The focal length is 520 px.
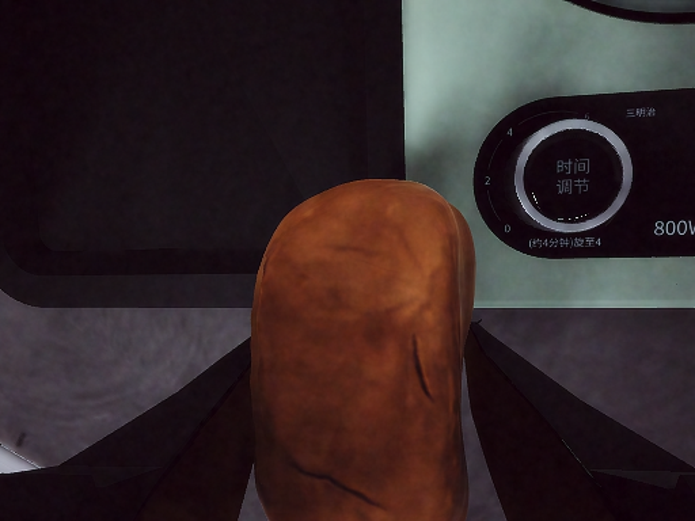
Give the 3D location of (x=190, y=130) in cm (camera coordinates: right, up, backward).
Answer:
(-5.9, 4.9, -19.5)

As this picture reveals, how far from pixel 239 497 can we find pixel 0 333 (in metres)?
0.236

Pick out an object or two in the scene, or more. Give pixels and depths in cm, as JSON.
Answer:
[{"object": "orange brown food", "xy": [384, 371], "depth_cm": 9.9}]

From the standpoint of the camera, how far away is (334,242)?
0.102m

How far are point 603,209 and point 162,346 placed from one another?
8.22 inches

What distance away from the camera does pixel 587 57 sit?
0.533 ft

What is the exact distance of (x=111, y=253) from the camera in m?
0.205

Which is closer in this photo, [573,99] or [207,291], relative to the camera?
[573,99]

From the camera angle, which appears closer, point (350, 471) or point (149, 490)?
point (149, 490)

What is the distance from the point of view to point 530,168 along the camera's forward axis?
149 mm

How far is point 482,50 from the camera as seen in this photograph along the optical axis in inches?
6.59

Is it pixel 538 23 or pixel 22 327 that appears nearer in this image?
pixel 538 23

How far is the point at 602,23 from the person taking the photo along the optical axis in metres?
0.161

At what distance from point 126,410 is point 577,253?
22.7 cm

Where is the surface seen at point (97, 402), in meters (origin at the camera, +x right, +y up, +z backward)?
(-0.130, -0.074, -0.270)

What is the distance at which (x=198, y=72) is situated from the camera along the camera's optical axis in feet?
0.631

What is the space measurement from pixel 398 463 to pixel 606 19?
14.7 centimetres

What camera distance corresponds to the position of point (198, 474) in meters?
0.087
